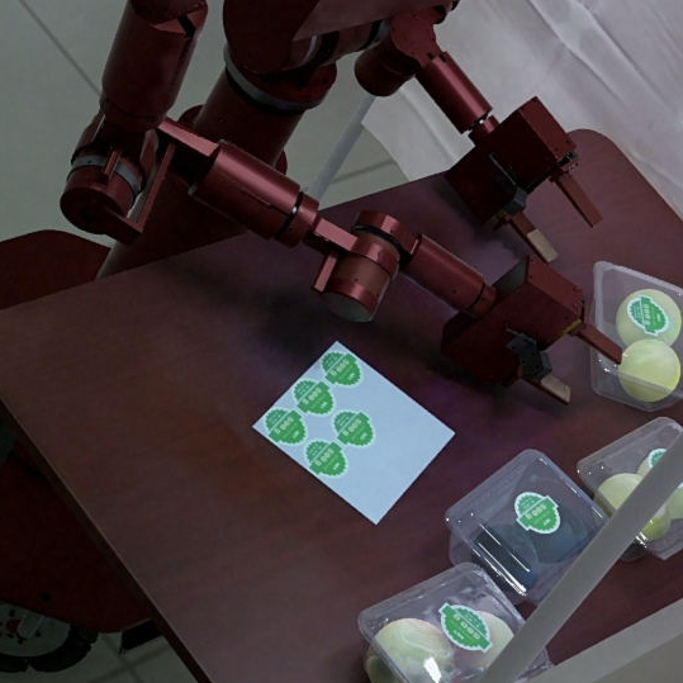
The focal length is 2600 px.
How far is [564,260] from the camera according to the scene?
299.8cm

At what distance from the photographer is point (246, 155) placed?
2.60m

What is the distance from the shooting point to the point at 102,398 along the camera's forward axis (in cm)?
254.8

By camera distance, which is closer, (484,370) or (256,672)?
(256,672)

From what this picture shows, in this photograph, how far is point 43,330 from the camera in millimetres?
2575

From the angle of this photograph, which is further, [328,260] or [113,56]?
[328,260]

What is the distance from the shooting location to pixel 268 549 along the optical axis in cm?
251.2

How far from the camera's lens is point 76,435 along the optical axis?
250.3cm

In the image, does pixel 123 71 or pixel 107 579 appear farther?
pixel 107 579

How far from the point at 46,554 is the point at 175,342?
0.53m

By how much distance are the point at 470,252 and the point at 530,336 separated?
0.785 ft

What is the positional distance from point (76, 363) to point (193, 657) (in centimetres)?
34.5

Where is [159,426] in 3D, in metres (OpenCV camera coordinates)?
(-0.179, 0.083, 2.556)

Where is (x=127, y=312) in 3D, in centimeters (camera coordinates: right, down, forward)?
(-21.7, -3.0, 264.0)

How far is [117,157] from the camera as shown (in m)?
2.49

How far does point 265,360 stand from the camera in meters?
2.68

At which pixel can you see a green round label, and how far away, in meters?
(460,630), 2.431 meters

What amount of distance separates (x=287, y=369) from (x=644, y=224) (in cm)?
61.7
